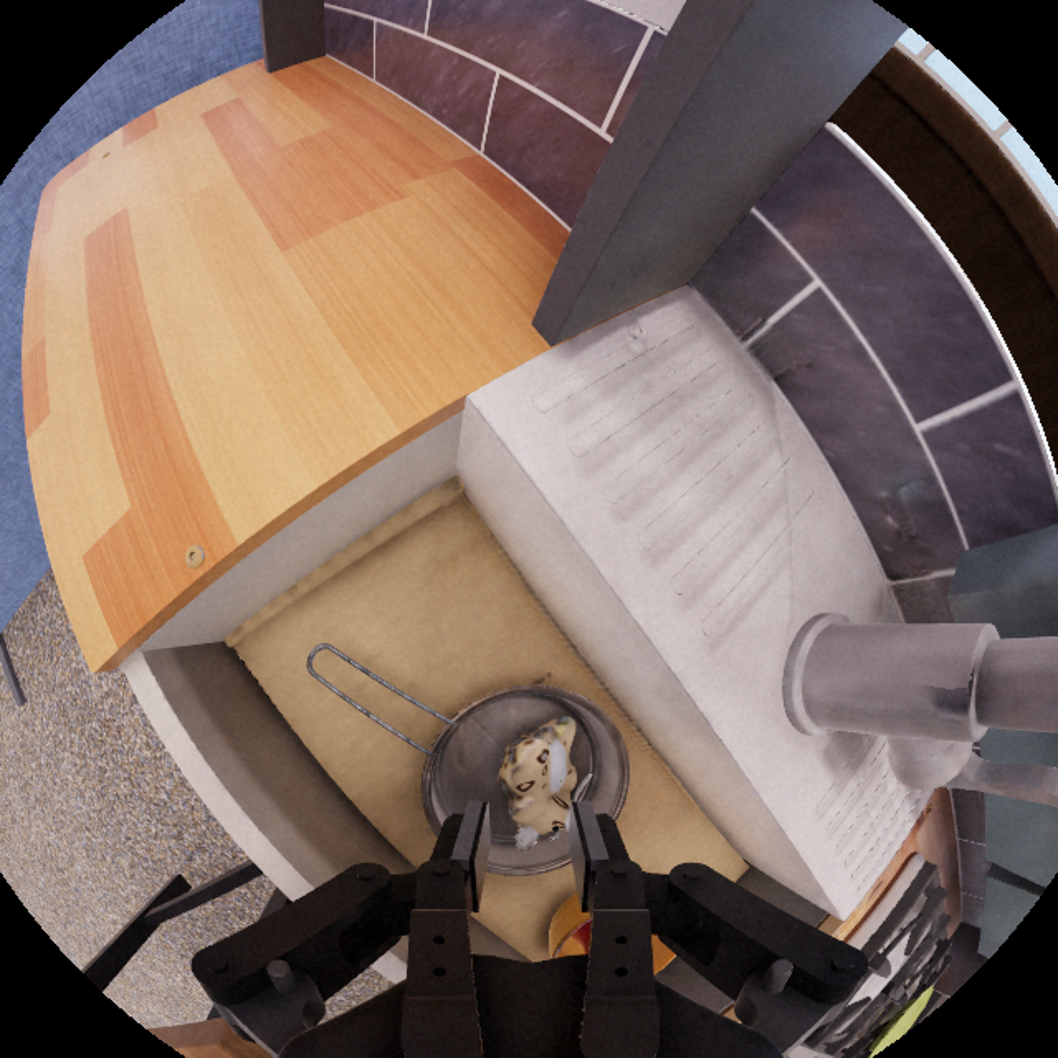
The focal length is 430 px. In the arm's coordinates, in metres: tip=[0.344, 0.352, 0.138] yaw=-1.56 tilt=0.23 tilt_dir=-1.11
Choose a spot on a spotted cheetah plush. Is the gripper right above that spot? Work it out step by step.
Spotted cheetah plush: at (544, 779)
Where the gripper would land: (509, 787)
Error right in the image ≈ 0.015 m
Error up in the image ≈ 0.003 m
Image right, in the arm's axes = (cos(yaw), sin(yaw)) = (cos(-1.56), sin(-1.56)) = (0.011, -1.000)
Image up, in the arm's axes = (-sin(yaw), cos(yaw)) = (1.000, 0.011)
Move = error right * image right + error up * image up = 0.015 * (0.011, -1.000) + 0.003 * (1.000, 0.011) = (0.003, -0.015) m
New position = tip + move = (0.344, 0.352) + (0.003, -0.015) = (0.347, 0.337) m
Length of the move = sqrt(0.003^2 + (-0.015)^2) = 0.015 m
Lined up (within 0.02 m)? 0.015 < 0.02, so yes
